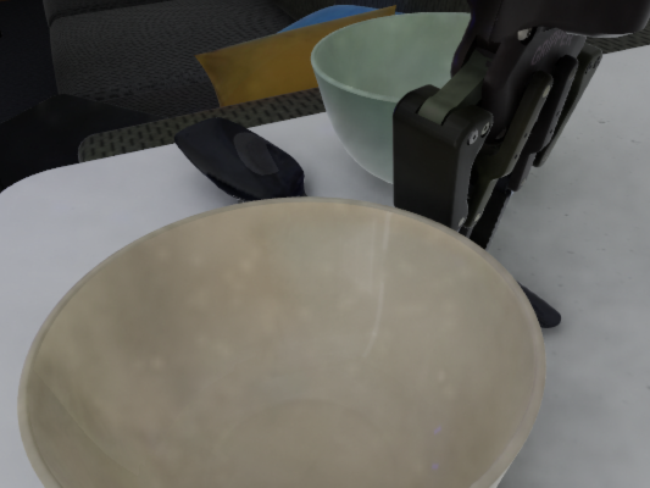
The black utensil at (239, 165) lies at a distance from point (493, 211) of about 7 in.
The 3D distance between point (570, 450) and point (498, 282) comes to 3 in.
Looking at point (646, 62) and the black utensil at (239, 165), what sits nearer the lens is the black utensil at (239, 165).
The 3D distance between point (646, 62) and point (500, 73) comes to 16 in.
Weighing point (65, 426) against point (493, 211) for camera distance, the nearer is point (65, 426).
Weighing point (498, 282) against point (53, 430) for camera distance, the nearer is point (53, 430).
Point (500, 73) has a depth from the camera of 9 in.
